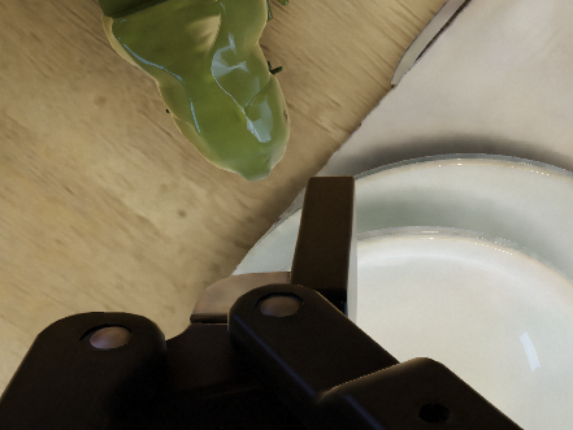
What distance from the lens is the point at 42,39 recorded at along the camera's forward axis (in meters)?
0.333

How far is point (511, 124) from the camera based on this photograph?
33.7 centimetres

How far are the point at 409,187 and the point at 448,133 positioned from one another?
0.024 metres

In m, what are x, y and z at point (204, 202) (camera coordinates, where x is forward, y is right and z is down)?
(0.357, -0.027, -0.004)

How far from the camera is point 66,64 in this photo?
33.6 cm

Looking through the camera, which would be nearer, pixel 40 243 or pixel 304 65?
pixel 304 65

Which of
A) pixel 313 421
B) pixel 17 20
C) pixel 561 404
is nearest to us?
pixel 313 421

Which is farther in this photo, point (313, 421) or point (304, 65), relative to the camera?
point (304, 65)

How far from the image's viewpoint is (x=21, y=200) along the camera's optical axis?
358 millimetres

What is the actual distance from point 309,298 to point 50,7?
232 millimetres

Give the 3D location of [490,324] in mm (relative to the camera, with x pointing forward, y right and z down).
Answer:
(357, 69, 37)

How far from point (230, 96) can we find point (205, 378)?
17.5 cm

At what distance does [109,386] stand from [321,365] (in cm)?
2.1

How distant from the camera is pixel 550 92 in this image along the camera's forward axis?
33.3 centimetres

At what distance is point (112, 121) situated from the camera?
1.130 ft

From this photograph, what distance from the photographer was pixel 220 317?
0.129 m

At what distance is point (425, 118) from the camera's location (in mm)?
338
